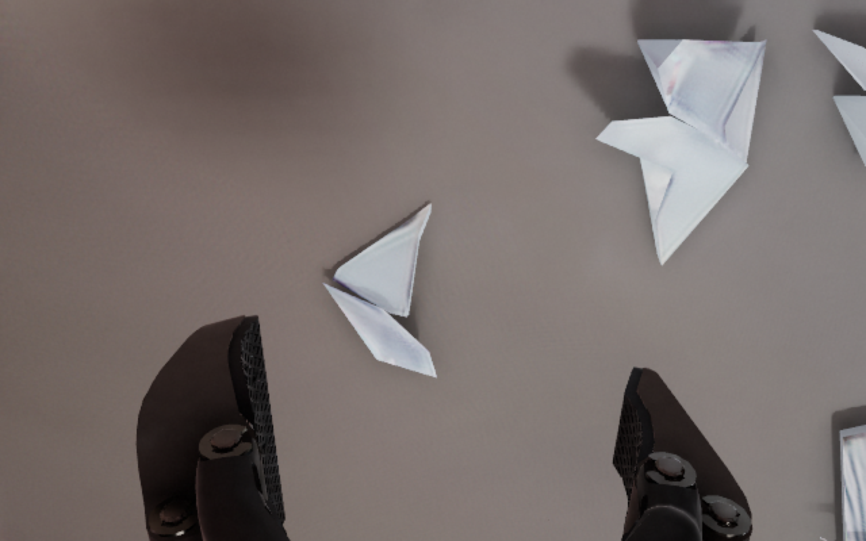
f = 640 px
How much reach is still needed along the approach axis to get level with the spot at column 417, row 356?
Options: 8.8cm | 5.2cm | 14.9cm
8.8cm
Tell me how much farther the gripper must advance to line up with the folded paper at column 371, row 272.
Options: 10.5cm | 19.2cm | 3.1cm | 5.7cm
10.5cm
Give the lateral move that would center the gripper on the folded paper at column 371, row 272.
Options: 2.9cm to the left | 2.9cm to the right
2.9cm to the left
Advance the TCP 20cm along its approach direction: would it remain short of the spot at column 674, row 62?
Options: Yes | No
No
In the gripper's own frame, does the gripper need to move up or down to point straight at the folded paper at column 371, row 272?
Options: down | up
down
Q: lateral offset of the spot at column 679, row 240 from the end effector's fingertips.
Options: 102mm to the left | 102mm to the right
102mm to the right
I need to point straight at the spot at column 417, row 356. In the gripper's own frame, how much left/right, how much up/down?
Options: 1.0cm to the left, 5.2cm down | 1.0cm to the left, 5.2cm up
1.0cm to the left, 5.2cm down
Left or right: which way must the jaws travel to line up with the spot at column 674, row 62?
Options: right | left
right
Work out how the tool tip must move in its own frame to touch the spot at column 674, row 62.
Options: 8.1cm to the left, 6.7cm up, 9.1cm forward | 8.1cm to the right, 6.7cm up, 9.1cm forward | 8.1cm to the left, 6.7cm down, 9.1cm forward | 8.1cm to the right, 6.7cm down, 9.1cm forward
8.1cm to the right, 6.7cm up, 9.1cm forward
